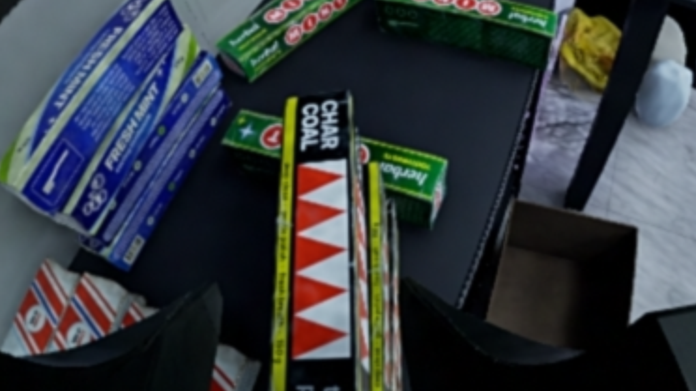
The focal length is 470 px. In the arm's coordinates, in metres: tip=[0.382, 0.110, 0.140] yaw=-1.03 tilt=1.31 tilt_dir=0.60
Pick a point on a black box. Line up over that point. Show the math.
Black box: pixel (330, 208)
Going straight down, the gripper lands at: (338, 319)
Error right in the picture ~ -0.002 m
Error up in the picture ~ 0.051 m
Picture right, in the arm's axes = (cos(yaw), sin(yaw)) = (cos(-1.03), sin(-1.03)) = (0.515, -0.857)
Picture up, in the arm's axes = (-sin(yaw), cos(yaw)) = (0.857, 0.515)
Move = error right * picture right + error up * picture up = -0.002 * (0.515, -0.857) + 0.051 * (0.857, 0.515) = (0.043, 0.028) m
Target = tip + move = (0.382, 0.110) + (0.043, 0.028) = (0.425, 0.138) m
Length of the move = sqrt(0.043**2 + 0.028**2) = 0.051 m
Lined up before the move (within 0.02 m)? 0.051 >= 0.02, so no
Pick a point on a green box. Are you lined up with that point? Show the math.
Green box: pixel (423, 23)
Going straight down, the gripper lands at: (338, 319)
Error right in the picture ~ 0.072 m
Error up in the picture ~ 0.328 m
Picture right, in the arm's axes = (cos(yaw), sin(yaw)) = (cos(-1.03), sin(-1.03)) = (0.515, -0.857)
Picture up, in the arm's axes = (-sin(yaw), cos(yaw)) = (0.857, 0.515)
Move = error right * picture right + error up * picture up = 0.072 * (0.515, -0.857) + 0.328 * (0.857, 0.515) = (0.318, 0.107) m
Target = tip + move = (0.382, 0.110) + (0.318, 0.107) = (0.700, 0.217) m
Length of the move = sqrt(0.318**2 + 0.107**2) = 0.336 m
Lined up (within 0.02 m)? 0.336 >= 0.02, so no
